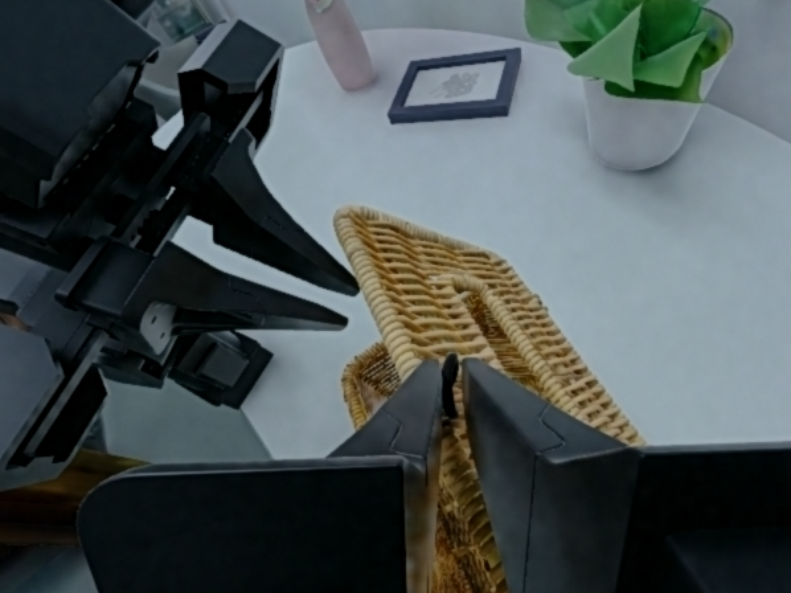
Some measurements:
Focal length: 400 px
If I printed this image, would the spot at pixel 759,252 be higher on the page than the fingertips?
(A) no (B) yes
(B)

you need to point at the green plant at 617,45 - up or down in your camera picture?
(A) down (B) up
(B)

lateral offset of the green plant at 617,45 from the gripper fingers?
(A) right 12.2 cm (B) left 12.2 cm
(A)

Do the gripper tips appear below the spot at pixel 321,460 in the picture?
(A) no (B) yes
(A)

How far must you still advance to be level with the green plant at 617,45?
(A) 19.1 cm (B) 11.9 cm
(A)

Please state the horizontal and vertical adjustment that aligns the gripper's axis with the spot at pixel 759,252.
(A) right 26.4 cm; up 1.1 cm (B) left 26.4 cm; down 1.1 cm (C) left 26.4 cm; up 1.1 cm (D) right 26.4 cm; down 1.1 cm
(D)

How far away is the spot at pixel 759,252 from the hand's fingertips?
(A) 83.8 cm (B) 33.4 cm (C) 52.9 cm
(B)

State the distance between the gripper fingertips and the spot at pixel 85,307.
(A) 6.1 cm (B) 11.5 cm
(B)

